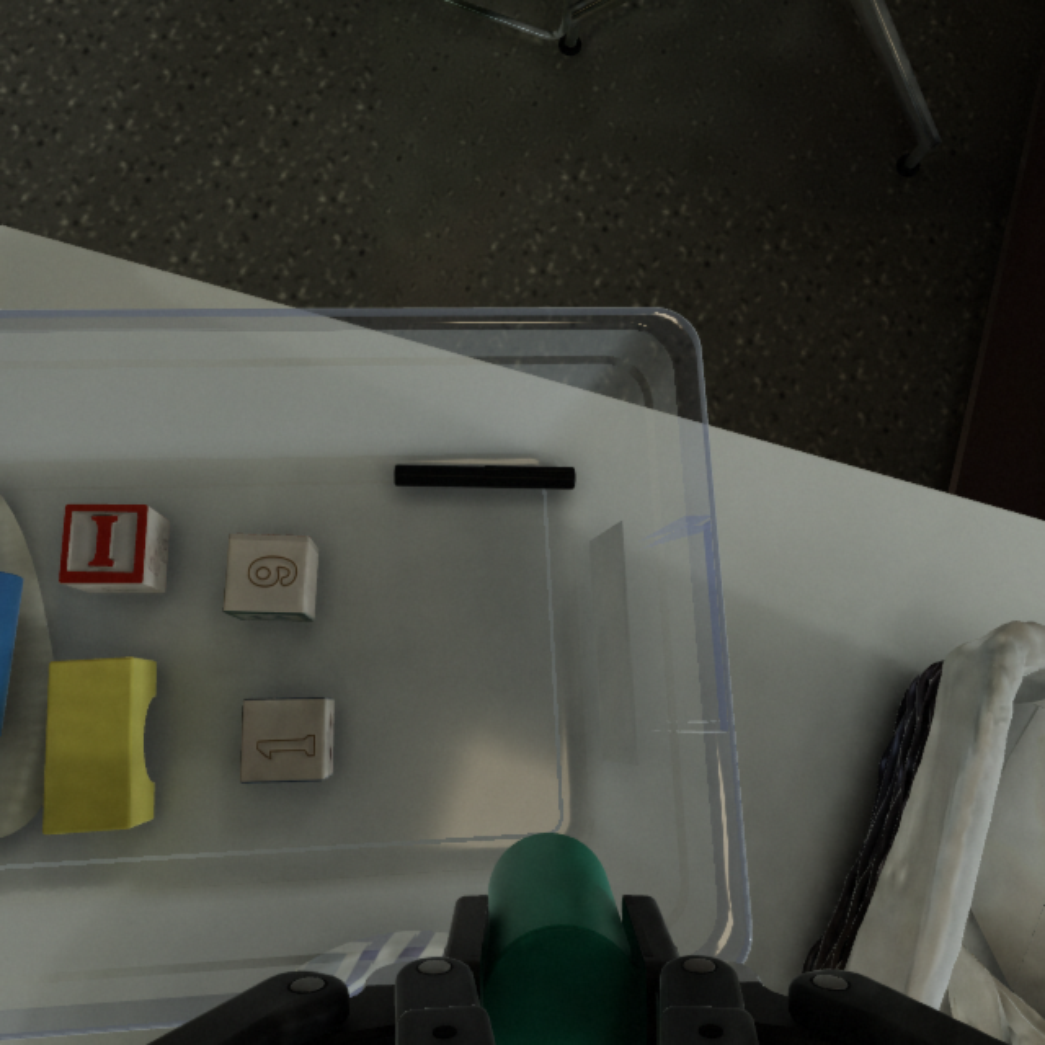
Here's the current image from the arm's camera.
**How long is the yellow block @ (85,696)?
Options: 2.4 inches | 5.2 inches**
2.4 inches

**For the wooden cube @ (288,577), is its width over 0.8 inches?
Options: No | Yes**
Yes

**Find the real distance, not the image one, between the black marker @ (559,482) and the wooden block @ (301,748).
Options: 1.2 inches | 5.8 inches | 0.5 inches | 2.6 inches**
5.8 inches

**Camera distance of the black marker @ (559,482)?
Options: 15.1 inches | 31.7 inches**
15.1 inches

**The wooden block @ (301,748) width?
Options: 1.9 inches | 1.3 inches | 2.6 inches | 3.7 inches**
1.3 inches

